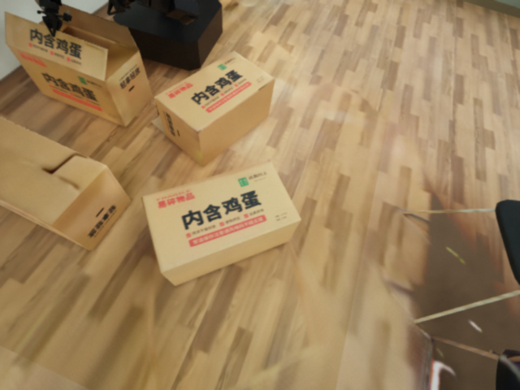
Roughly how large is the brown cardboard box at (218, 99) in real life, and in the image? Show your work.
Actual size ~ 68.2 cm
Edge pixels: (170, 138), (259, 68)
Size in pixels = sqrt((259 - 170)**2 + (138 - 68)**2) = 113 px
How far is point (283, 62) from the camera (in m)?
2.144
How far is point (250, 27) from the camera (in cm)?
232.0
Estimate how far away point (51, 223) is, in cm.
100.6
